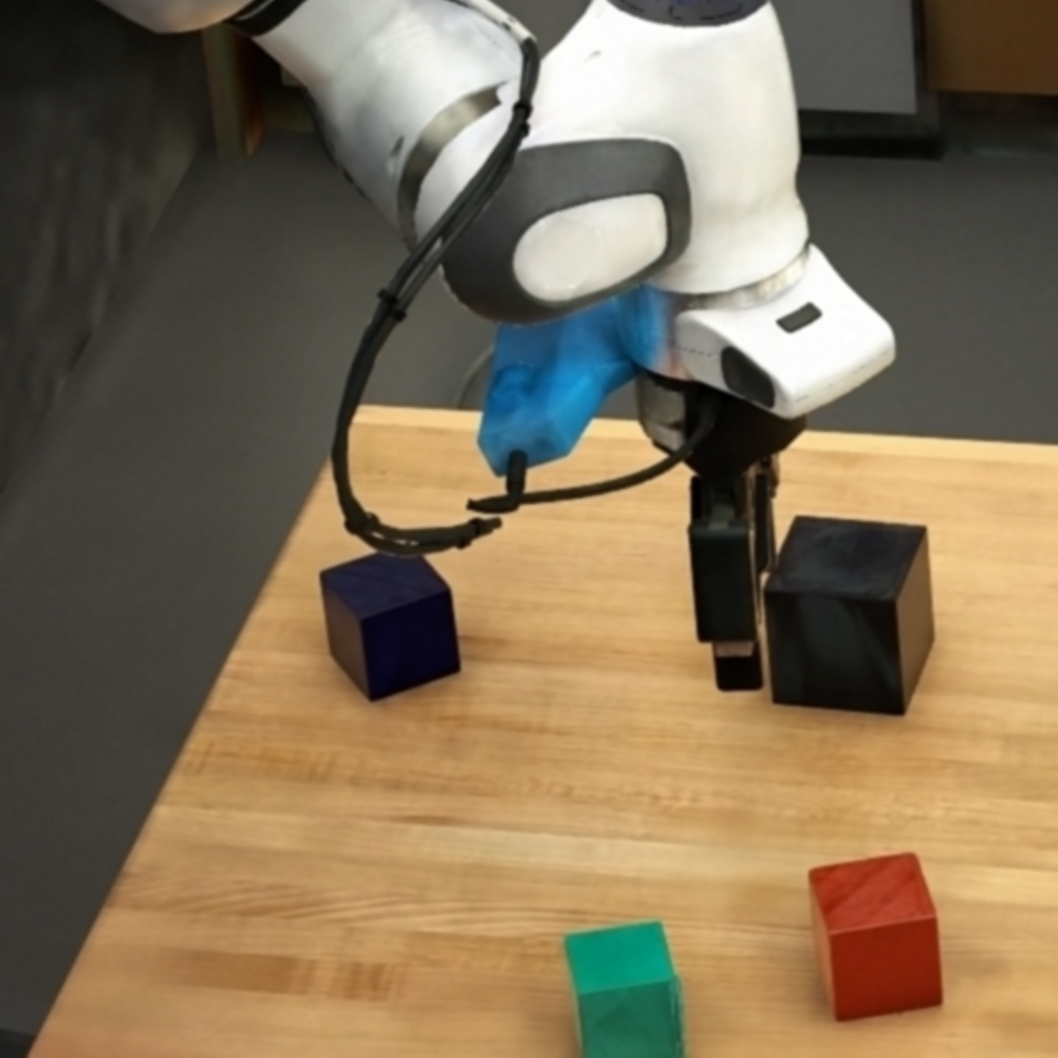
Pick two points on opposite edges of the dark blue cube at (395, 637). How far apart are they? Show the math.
Real size ≈ 6.9 cm
Opposite edges: (368, 556), (413, 688)
Size in pixels = √((413 - 368)² + (688 - 556)²) = 139 px
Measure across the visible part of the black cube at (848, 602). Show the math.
Real size ≈ 9.3 cm
Opposite edges: (840, 709), (856, 519)
Size in pixels = √((856 - 840)² + (709 - 519)²) = 191 px
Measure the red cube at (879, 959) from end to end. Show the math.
Real size ≈ 7.0 cm
Opposite edges: (864, 860), (888, 1013)
Size in pixels = √((888 - 864)² + (1013 - 860)²) = 155 px
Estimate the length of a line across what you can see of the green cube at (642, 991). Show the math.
Real size ≈ 5.1 cm
Opposite edges: (571, 1000), (682, 987)
Size in pixels = √((682 - 571)² + (1000 - 987)²) = 112 px
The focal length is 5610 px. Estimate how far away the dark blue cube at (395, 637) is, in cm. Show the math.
Distance = focal length · real size / size in pixels = 5610 · 6.9 / 139 = 278.5 cm
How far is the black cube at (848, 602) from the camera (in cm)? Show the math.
Distance = focal length · real size / size in pixels = 5610 · 9.3 / 191 = 273.2 cm
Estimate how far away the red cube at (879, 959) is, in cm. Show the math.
Distance = focal length · real size / size in pixels = 5610 · 7.0 / 155 = 253.4 cm
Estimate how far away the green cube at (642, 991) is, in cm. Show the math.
Distance = focal length · real size / size in pixels = 5610 · 5.1 / 112 = 255.5 cm
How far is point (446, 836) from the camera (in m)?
2.642
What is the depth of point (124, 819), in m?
4.386
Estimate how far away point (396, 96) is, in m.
2.411
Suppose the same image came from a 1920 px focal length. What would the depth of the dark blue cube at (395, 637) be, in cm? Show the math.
Distance = focal length · real size / size in pixels = 1920 · 6.9 / 139 = 95.3 cm
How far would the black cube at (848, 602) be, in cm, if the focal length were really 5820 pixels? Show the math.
Distance = focal length · real size / size in pixels = 5820 · 9.3 / 191 = 283.4 cm
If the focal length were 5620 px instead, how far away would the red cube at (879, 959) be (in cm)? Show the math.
Distance = focal length · real size / size in pixels = 5620 · 7.0 / 155 = 253.8 cm
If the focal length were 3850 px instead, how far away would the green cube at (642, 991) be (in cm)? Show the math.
Distance = focal length · real size / size in pixels = 3850 · 5.1 / 112 = 175.3 cm
